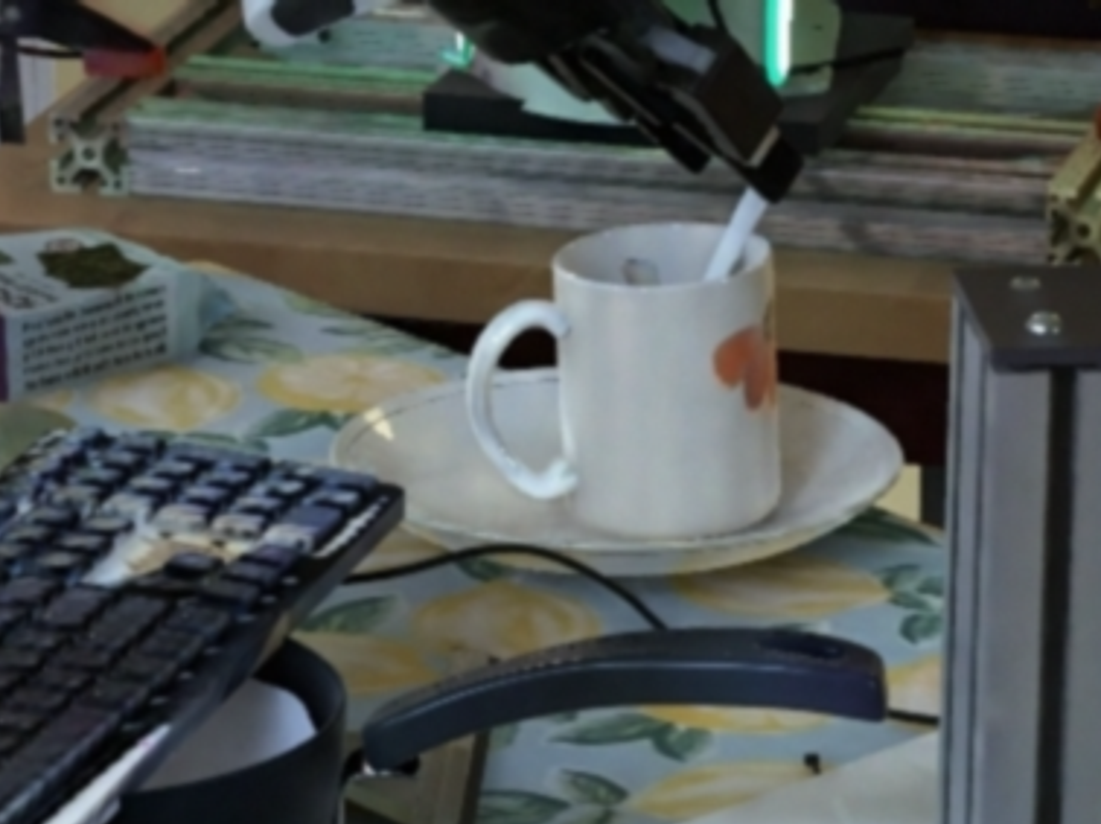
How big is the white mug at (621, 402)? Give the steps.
True span ≈ 12.4 cm
Edges: (616, 227), (626, 538)
Span in pixels = √((626 − 616)² + (538 − 227)²) = 311 px
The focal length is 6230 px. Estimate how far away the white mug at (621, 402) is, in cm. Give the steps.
Distance = focal length × true span ÷ span in pixels = 6230 × 12.4 ÷ 311 = 248.4 cm
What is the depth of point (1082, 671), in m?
1.743
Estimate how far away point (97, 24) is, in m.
2.945
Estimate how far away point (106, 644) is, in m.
1.968
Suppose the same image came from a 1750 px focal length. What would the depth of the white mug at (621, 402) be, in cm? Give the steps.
Distance = focal length × true span ÷ span in pixels = 1750 × 12.4 ÷ 311 = 69.8 cm
